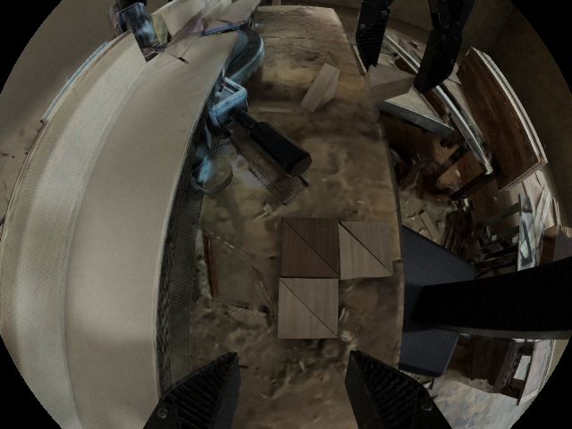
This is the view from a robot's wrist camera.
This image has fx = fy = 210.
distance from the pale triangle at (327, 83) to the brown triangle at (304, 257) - 0.221 metres
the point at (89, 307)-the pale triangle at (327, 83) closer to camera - the point at (89, 307)
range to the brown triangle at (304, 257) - 0.175 metres
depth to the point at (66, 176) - 0.115 metres
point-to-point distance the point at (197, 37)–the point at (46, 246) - 0.321 metres
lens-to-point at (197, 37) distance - 0.220 metres
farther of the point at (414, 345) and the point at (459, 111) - the point at (459, 111)
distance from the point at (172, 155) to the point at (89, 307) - 0.138 metres
